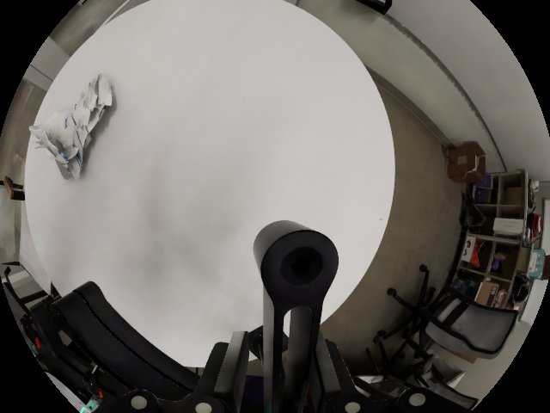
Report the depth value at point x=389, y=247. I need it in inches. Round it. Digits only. 47
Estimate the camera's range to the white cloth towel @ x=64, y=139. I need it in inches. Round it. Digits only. 8
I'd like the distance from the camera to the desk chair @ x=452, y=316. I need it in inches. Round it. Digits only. 29
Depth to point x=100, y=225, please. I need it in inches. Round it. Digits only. 10
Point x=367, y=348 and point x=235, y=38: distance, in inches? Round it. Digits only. 78
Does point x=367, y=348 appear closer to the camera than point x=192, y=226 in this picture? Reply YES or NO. NO
